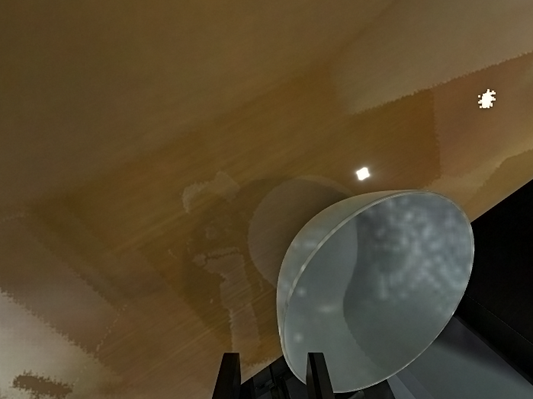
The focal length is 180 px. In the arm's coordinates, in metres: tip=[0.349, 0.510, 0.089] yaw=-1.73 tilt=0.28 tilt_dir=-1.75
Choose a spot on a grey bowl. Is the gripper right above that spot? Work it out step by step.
Grey bowl: pixel (366, 300)
Going straight down, the gripper lands at: (247, 270)
Error right in the picture ≈ 0.135 m
Error up in the picture ≈ -0.053 m
Picture right, in the arm's axes = (cos(yaw), sin(yaw)) = (cos(-1.73), sin(-1.73)) = (-0.159, -0.987)
Picture up, in the arm's axes = (-sin(yaw), cos(yaw)) = (0.987, -0.159)
Move = error right * picture right + error up * picture up = 0.135 * (-0.159, -0.987) + (-0.053) * (0.987, -0.159) = (-0.074, -0.125) m
New position = tip + move = (0.349, 0.510) + (-0.074, -0.125) = (0.275, 0.385) m
Distance to move = sqrt((-0.074)^2 + (-0.125)^2) = 0.145 m
Lined up (within 0.02 m)? 0.145 >= 0.02, so no
